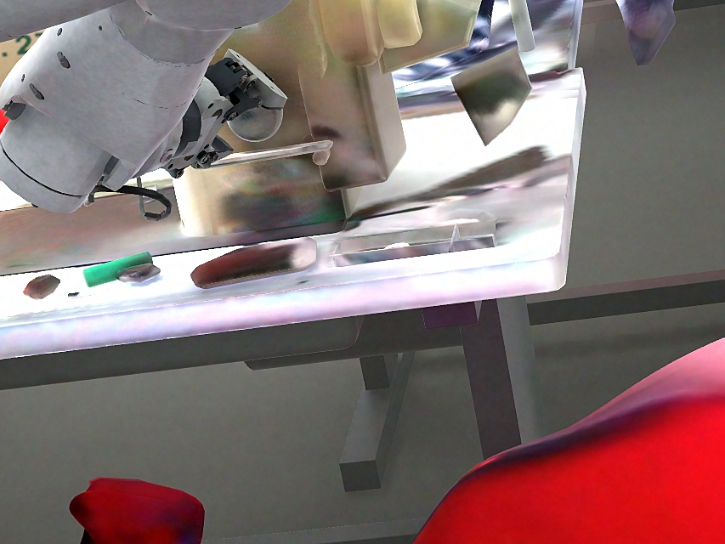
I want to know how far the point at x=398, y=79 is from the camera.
2.21 m
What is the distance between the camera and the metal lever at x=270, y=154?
1.83 m
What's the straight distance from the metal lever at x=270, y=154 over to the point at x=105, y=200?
0.27 m
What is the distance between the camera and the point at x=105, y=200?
2.04 m
